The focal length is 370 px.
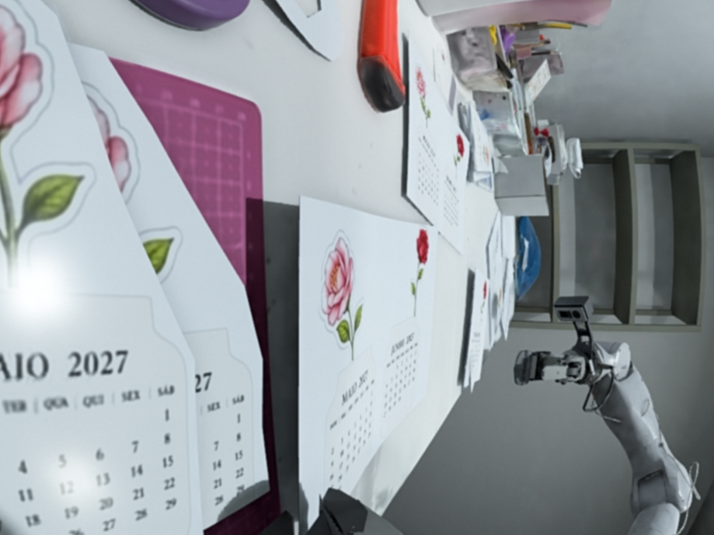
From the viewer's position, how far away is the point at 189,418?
0.274 ft

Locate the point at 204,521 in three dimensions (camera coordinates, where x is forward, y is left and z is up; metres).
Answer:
(0.089, 0.044, -0.079)

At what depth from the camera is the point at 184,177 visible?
0.306 feet

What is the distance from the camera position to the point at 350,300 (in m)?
0.15

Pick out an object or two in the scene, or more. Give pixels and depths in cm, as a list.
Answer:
- pink rose calendar card (58, 331): 5.4 cm
- white sheet (345, 380): 15.2 cm
- purple scissors (182, 1): 7.6 cm

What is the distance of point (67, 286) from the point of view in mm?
57

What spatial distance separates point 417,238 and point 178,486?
0.22m

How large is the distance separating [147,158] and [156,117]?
1.6cm

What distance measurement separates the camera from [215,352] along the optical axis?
0.10 metres

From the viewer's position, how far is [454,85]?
0.43 metres

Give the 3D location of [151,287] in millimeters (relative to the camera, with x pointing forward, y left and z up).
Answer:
(75, 46, -5)

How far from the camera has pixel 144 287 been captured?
7.4cm

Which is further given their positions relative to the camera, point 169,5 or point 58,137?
point 169,5

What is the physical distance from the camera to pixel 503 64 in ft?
1.34

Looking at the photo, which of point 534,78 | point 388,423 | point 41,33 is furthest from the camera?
point 534,78

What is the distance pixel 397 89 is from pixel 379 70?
2.1 cm

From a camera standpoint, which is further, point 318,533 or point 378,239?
point 378,239

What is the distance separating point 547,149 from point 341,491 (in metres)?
0.98
